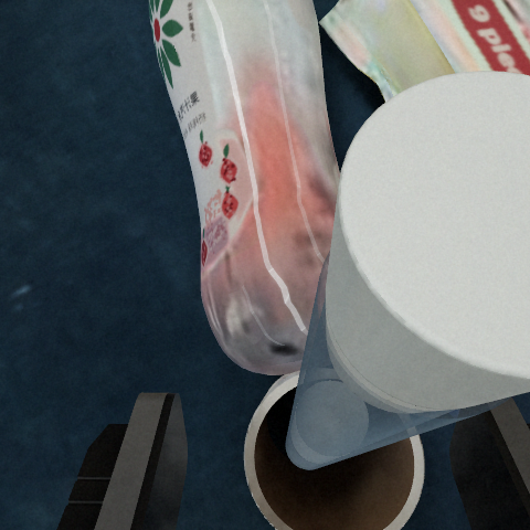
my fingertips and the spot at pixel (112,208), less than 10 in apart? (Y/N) Y
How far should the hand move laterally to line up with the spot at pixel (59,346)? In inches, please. 4.3 left
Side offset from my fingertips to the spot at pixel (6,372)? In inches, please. 5.3 left
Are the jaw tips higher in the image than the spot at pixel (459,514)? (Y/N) Y
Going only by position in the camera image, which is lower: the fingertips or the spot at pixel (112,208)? the fingertips
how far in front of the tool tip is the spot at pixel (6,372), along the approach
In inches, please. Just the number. 4.0
